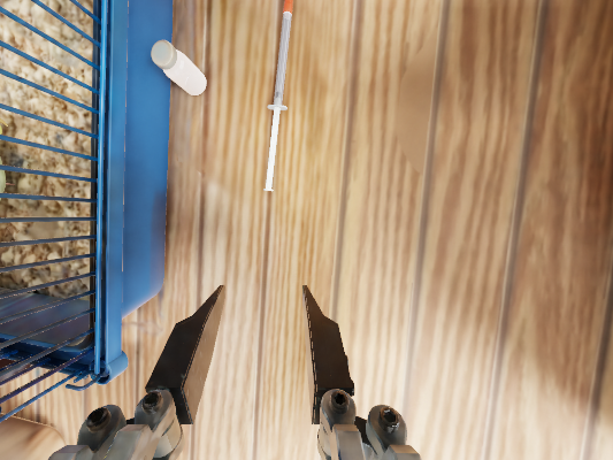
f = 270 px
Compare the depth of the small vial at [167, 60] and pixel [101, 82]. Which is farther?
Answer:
The small vial at [167, 60].
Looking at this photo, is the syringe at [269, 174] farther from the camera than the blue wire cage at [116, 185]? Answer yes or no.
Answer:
Yes.
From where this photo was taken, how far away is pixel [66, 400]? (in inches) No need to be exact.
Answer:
~11 inches.
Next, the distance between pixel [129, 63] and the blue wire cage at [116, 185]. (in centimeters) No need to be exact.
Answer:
~10 centimeters.
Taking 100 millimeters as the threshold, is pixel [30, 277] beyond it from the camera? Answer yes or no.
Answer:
Yes.
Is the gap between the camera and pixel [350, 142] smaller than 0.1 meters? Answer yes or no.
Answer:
No.
